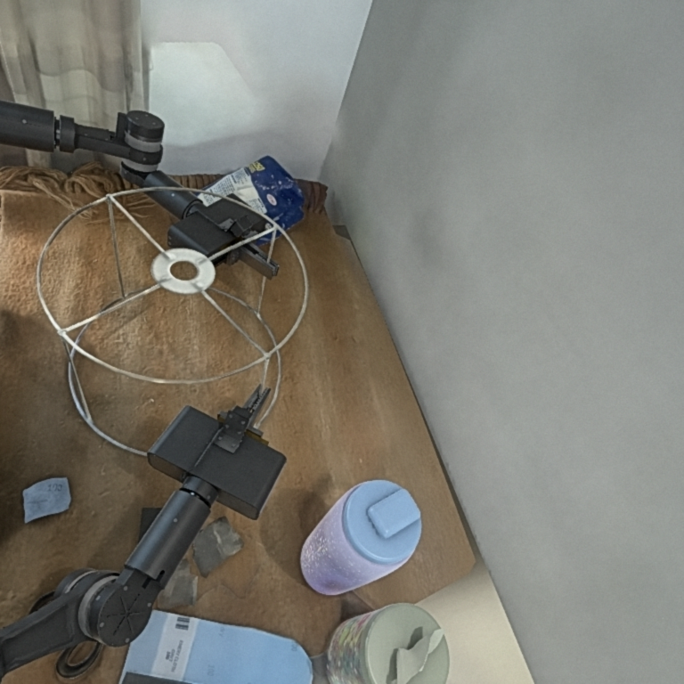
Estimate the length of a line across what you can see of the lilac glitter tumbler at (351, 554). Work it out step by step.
Actual size ~ 8.3 cm
Edge pixels: (325, 515), (370, 581)
Size in the image = sqrt((370 - 325)**2 + (581 - 515)**2) = 80 px
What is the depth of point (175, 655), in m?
0.577
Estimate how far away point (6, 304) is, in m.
0.765
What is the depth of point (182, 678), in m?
0.568
